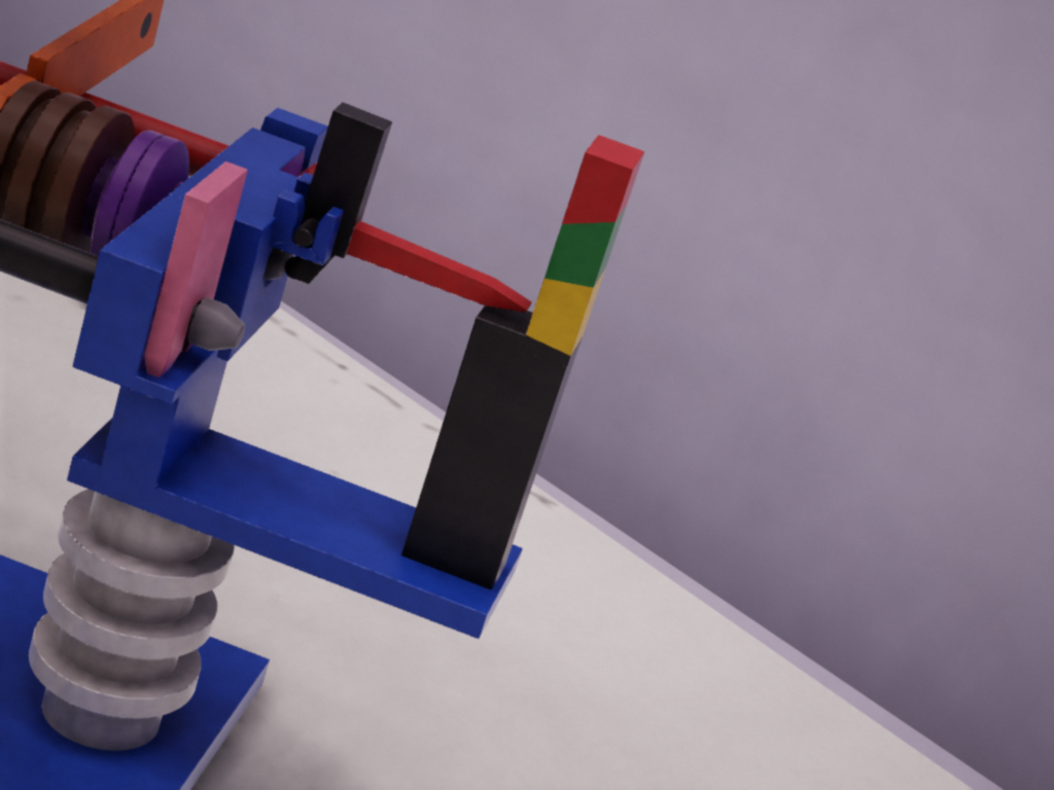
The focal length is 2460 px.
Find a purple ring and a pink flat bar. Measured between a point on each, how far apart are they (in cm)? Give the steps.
Purple ring: at (106, 187), depth: about 62.6 cm
Pink flat bar: at (189, 244), depth: about 57.5 cm
Difference in the image plane: about 3.3 cm
Depth difference = 62.6 - 57.5 = 5.1 cm
Straight-line distance = sqrt(difference in the image plane^2 + depth difference^2) = sqrt(3.3^2 + 5.1^2) = 6.1 cm
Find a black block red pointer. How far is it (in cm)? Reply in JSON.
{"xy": [342, 170], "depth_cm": 62.5}
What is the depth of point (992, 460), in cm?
88.7
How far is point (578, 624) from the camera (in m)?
0.854
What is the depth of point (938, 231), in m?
0.887
